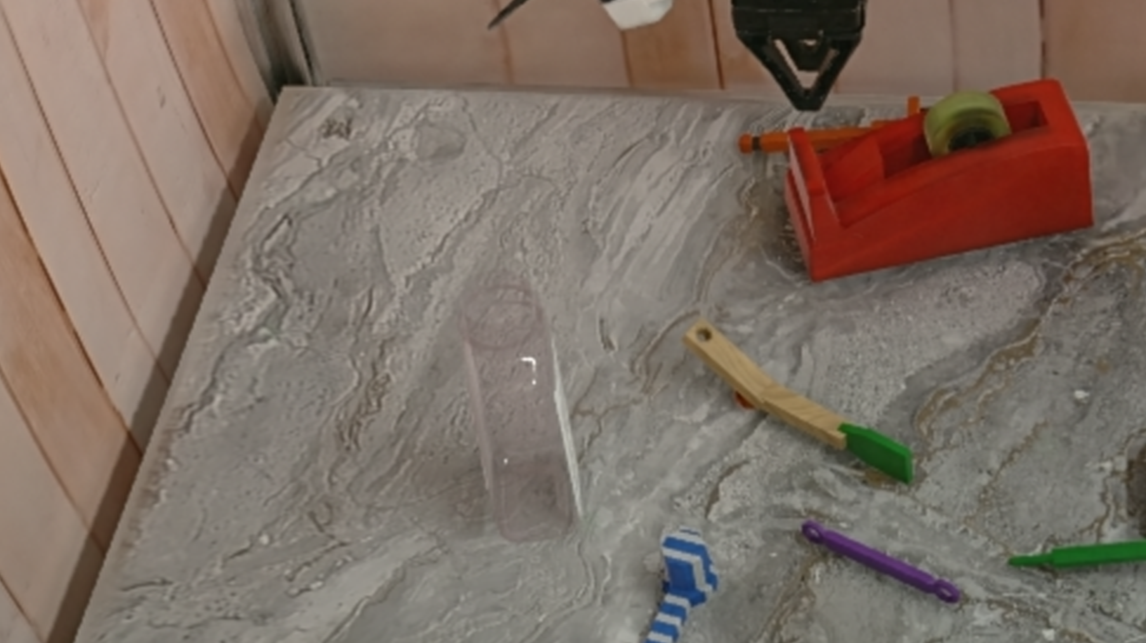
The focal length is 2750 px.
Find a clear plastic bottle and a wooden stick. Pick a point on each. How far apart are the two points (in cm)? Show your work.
Clear plastic bottle: pixel (545, 498), depth ~ 131.1 cm
Wooden stick: pixel (828, 425), depth ~ 134.1 cm
Gap across the image ~ 14.3 cm
Depth gap = 134.1 - 131.1 = 3.0 cm
Straight-line distance = sqrt(gap across the image**2 + depth gap**2) = sqrt(14.3**2 + 3.0**2) = 14.6 cm
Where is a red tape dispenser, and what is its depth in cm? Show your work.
Location: (1000, 199)
Edge pixels: (787, 208), (1088, 148)
Size in pixels = sqrt((1088 - 787)**2 + (208 - 148)**2) = 307 px
True size ~ 15.8 cm
Distance = focal length * true size / size in pixels = 2750 * 15.8 / 307 = 141.5 cm
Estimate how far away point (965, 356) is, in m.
1.379
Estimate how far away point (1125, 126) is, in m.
1.479
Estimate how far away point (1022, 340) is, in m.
1.381
